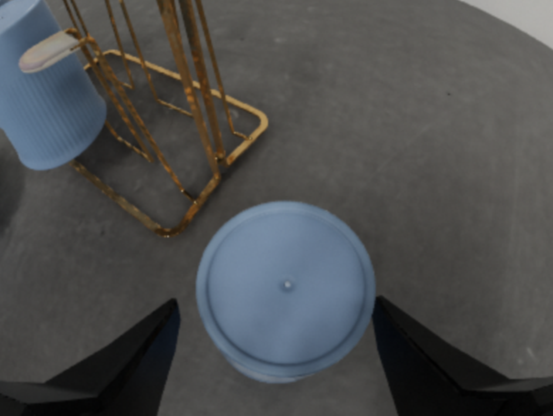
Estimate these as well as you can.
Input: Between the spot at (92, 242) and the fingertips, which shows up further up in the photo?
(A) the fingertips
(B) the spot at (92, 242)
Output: (B) the spot at (92, 242)
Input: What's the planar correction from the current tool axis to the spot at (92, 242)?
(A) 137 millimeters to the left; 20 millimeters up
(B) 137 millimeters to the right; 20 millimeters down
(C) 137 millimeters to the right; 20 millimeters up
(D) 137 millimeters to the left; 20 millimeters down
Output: (D) 137 millimeters to the left; 20 millimeters down
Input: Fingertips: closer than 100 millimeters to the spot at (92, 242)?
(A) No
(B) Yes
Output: (A) No
